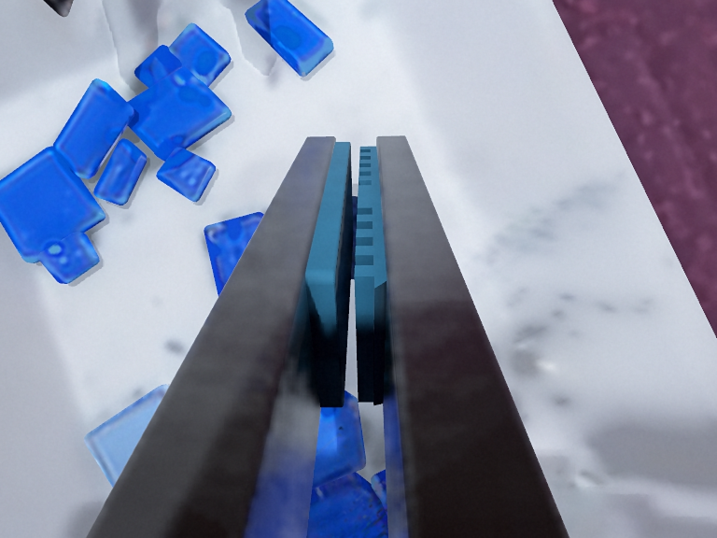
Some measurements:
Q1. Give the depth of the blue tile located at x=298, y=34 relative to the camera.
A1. 91 millimetres

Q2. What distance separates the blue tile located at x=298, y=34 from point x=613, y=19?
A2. 79 millimetres

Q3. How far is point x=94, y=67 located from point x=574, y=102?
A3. 110 millimetres

